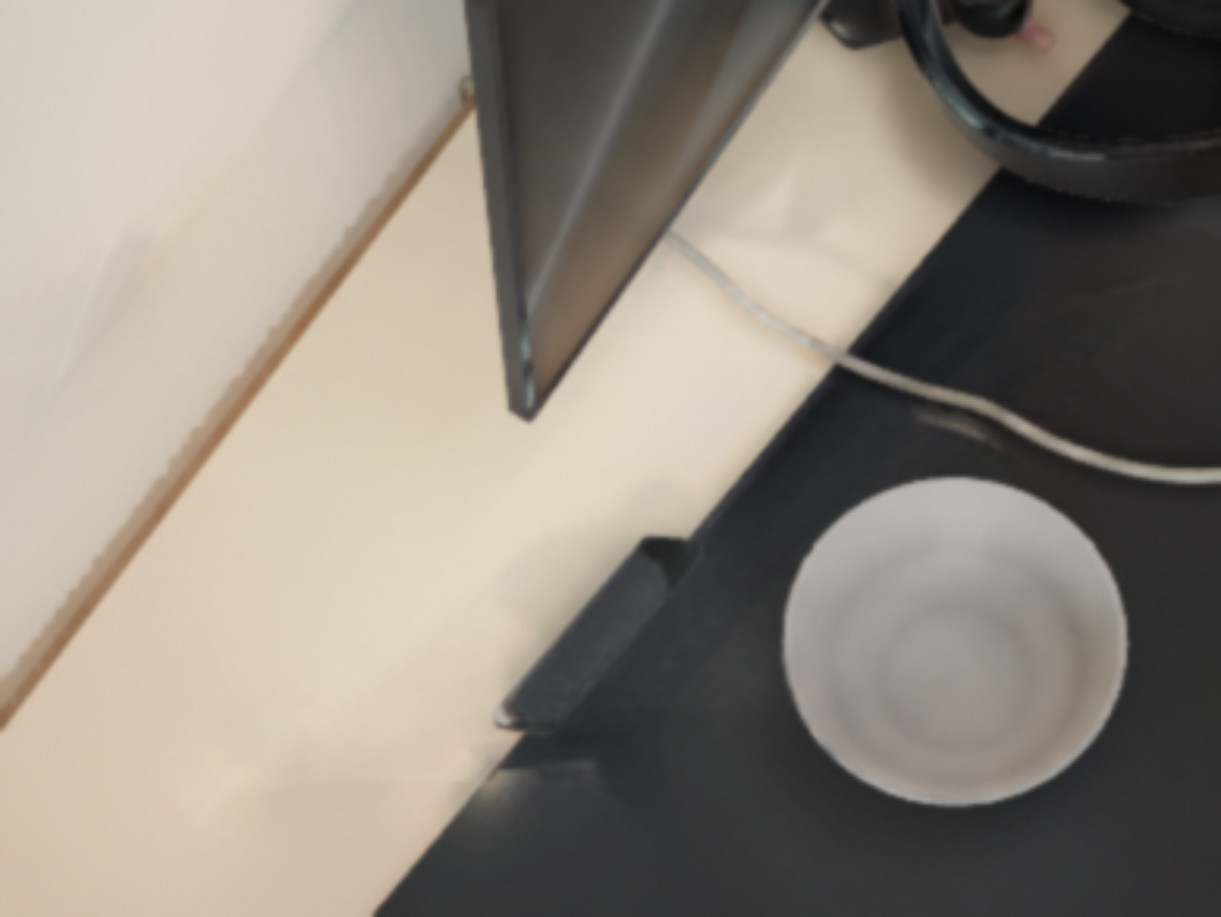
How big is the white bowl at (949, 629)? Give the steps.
Actual span ≈ 12.5 cm
Opposite edges: (782, 640), (1126, 640)
Span in the image = 1126 − 782 = 344 px
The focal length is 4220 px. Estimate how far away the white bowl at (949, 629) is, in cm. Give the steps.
Distance = focal length × actual span / span in the image = 4220 × 12.5 / 344 = 153.3 cm
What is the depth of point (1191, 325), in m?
1.642
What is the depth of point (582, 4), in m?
1.386
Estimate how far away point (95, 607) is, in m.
1.623
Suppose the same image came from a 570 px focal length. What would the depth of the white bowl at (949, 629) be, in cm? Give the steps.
Distance = focal length × actual span / span in the image = 570 × 12.5 / 344 = 20.7 cm
